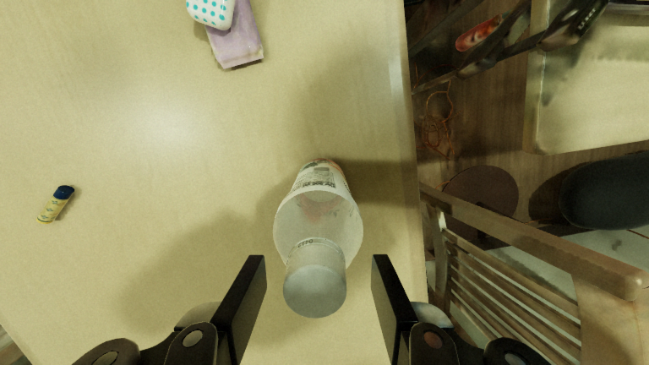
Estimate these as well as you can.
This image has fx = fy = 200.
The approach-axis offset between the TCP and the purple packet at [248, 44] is 175 mm.
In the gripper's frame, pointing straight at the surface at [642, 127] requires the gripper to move up.
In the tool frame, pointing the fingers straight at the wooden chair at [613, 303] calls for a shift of 368 mm right and 144 mm down.
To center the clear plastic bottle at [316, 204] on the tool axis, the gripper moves 2 mm left and 24 mm up.
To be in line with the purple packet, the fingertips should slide 85 mm left.
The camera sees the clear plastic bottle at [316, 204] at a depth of 127 mm.
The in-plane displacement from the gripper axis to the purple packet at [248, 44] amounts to 85 mm left and 163 mm up.
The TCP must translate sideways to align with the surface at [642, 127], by 394 mm right.
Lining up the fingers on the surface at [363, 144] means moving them 57 mm right and 48 mm up.
